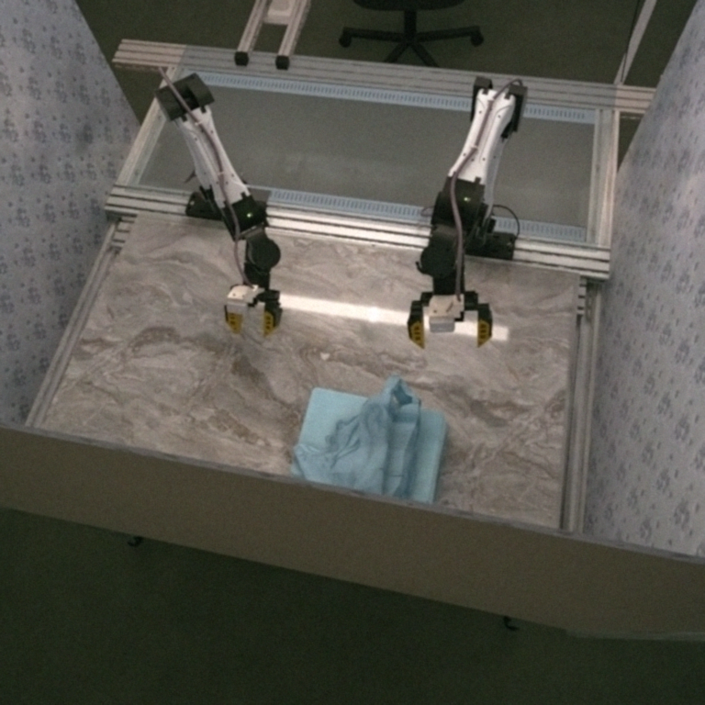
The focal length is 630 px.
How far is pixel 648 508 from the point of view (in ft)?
3.06

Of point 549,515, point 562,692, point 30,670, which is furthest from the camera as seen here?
point 30,670

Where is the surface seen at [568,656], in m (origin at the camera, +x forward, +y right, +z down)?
(1.811, 0.623, 0.877)

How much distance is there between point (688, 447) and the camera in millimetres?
824

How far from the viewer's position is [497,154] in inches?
47.58

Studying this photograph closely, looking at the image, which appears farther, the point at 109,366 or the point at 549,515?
the point at 109,366

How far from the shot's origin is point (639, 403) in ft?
3.45

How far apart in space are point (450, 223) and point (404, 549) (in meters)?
0.68

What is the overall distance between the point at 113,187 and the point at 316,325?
685mm

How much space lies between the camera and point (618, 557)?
1.175ft

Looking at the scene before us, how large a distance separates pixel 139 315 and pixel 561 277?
97.8 centimetres

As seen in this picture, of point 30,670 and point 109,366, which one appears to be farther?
point 30,670

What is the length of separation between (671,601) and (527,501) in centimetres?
76.8

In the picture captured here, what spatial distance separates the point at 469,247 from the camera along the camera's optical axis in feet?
4.75

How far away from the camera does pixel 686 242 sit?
954 millimetres

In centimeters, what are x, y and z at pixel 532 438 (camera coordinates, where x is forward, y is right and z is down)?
(128.7, 36.9, 17.6)

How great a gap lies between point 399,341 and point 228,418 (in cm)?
41.1

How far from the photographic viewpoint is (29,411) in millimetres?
1449

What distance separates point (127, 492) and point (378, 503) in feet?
1.02

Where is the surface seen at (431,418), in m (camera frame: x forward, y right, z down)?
(1.227, 0.155, 0.128)

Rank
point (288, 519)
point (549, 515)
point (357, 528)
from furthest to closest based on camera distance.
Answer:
point (549, 515) > point (288, 519) > point (357, 528)

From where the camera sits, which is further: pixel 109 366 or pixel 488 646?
pixel 488 646

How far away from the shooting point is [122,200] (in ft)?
5.30
